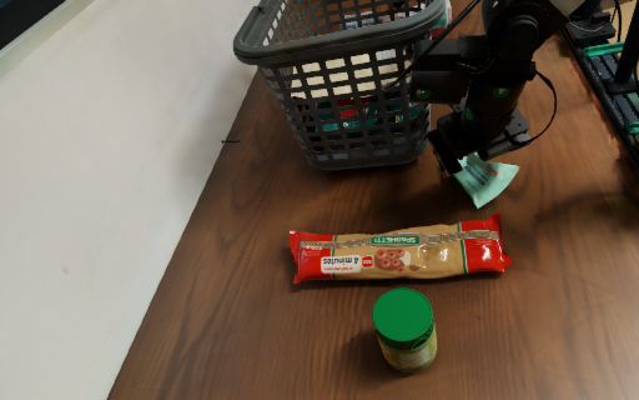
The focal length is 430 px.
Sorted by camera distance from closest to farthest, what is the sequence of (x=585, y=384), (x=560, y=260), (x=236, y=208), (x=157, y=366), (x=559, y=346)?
1. (x=585, y=384)
2. (x=559, y=346)
3. (x=560, y=260)
4. (x=157, y=366)
5. (x=236, y=208)

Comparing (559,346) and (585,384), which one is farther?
(559,346)

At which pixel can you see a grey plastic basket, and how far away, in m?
[331,143], 0.714 m

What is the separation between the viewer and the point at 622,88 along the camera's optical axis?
0.714m

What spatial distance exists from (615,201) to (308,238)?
43.6cm

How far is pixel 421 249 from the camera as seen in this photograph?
23.13 inches

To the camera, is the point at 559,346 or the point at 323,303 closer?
the point at 559,346

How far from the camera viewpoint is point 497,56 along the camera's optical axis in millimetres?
430

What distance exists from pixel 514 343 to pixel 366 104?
1.232 feet

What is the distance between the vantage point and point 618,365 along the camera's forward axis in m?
0.455

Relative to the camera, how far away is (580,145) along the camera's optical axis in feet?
2.252

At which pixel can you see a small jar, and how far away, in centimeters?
(423, 354), 47.4 centimeters

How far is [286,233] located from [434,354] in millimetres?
314

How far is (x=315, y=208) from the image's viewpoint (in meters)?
0.741

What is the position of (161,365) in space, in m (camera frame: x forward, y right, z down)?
(0.598, -0.221, 0.231)

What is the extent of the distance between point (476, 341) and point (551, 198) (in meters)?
0.260

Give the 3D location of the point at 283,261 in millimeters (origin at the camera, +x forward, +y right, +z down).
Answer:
(674, -56, 97)

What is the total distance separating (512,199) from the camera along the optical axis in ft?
2.119

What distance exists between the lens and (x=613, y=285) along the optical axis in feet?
1.693
